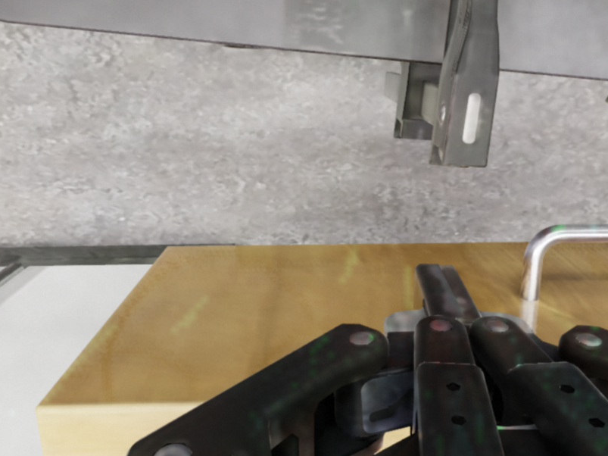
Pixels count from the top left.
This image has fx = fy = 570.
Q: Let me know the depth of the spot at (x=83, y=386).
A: 185 mm.
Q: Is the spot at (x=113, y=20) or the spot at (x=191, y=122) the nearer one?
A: The spot at (x=113, y=20).
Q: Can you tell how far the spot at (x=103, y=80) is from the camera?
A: 976 mm.
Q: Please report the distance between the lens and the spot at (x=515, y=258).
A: 287 mm.
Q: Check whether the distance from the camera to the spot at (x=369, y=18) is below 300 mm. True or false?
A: True.
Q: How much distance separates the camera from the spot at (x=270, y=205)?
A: 1028 mm.
